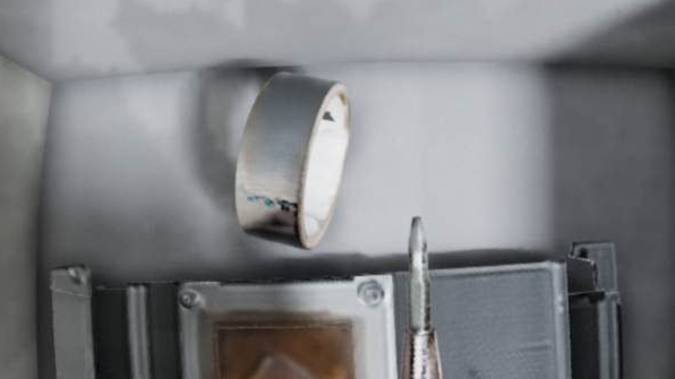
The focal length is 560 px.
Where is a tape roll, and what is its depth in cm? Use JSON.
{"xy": [296, 178], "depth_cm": 12.6}
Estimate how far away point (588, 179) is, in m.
0.165
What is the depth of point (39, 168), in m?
0.180
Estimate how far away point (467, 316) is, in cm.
15.0
